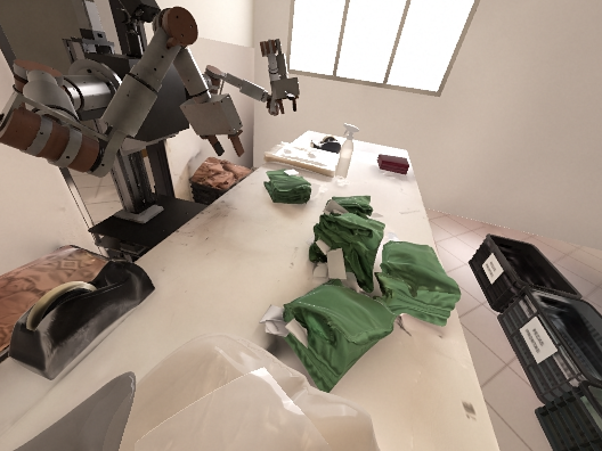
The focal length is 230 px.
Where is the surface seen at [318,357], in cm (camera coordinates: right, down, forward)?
(3.1, 21.7, 38.2)

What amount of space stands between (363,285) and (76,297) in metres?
0.55

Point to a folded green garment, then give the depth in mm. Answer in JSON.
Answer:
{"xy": [283, 177], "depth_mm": 923}

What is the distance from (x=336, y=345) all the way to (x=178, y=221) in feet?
4.16

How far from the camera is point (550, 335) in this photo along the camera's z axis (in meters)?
1.22

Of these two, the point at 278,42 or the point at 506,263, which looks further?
the point at 506,263

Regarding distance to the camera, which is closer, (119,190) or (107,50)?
(107,50)

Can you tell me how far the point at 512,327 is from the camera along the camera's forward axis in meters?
1.46

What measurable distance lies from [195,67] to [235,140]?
0.18 metres

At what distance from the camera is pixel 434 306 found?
49.8cm

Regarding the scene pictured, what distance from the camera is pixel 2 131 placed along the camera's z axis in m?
0.34

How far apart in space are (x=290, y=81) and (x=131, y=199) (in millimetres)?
1044

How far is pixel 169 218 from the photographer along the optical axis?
1366 mm

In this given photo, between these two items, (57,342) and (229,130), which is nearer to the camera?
(57,342)

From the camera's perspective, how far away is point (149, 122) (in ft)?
3.03

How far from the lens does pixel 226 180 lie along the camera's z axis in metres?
1.93

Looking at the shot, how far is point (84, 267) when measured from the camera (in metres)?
1.07

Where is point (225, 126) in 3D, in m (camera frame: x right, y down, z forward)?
(-0.192, -0.252, 0.598)

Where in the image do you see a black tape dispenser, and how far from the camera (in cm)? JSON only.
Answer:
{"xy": [67, 326], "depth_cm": 34.9}
